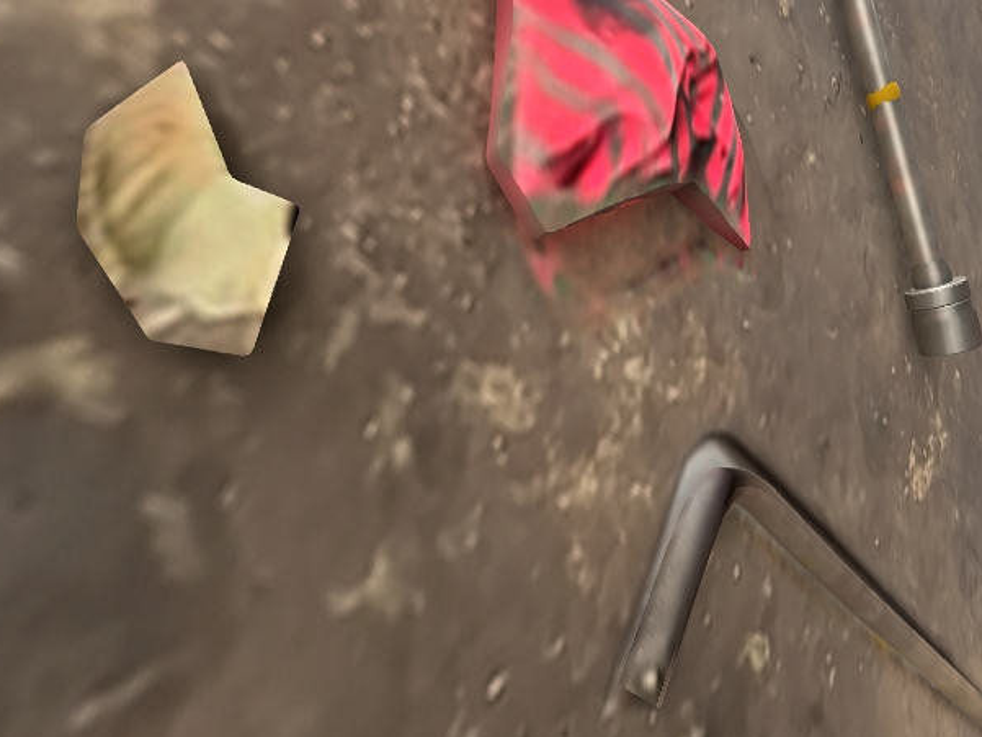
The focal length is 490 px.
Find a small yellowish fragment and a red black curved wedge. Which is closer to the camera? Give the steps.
Small yellowish fragment: pixel (195, 255), depth ≈ 10.6 cm
Red black curved wedge: pixel (644, 80), depth ≈ 16.9 cm
Compare the depths: 10.6 < 16.9
Answer: small yellowish fragment
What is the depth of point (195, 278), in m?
0.106
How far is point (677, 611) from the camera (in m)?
0.174
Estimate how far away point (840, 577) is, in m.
0.230
